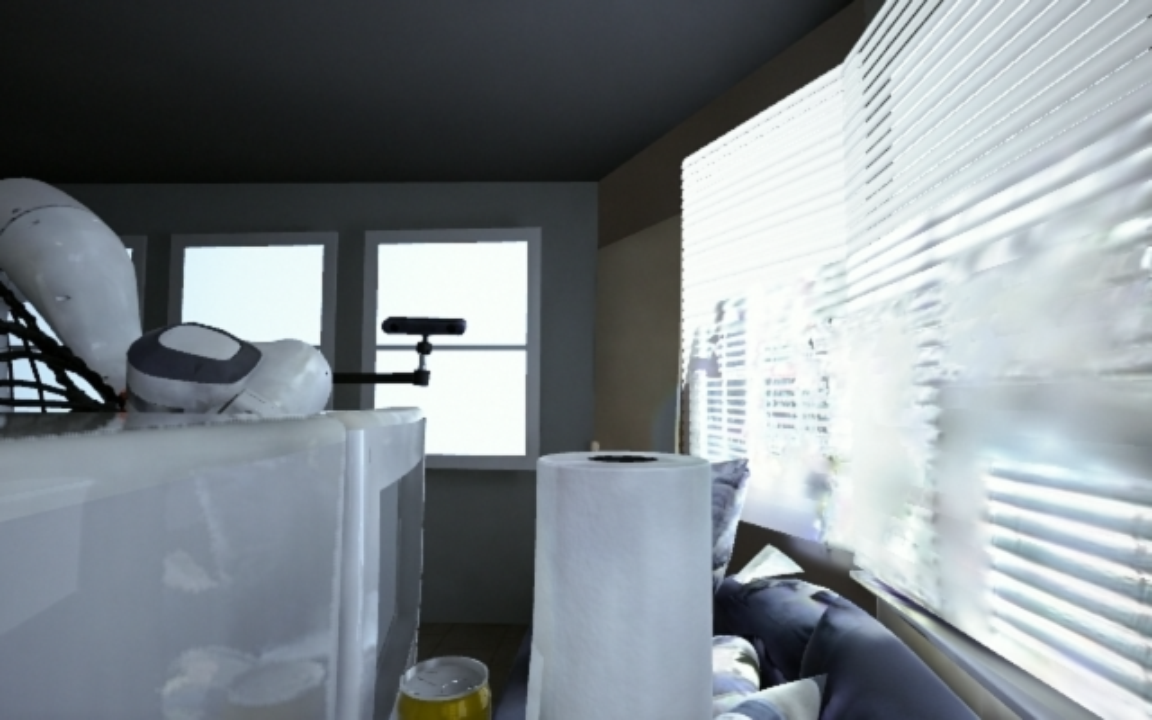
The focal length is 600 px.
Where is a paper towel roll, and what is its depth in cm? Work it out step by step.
Position in the image: (643, 564)
Endpoints: (535, 585), (712, 585)
Size in pixels = 712 − 535 = 177 px
True size ≈ 9.4 cm
Depth = focal length × true size ÷ size in pixels = 600 × 9.4 ÷ 177 = 31.9 cm
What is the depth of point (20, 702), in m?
0.115
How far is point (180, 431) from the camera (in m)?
0.178
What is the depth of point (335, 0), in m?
1.821
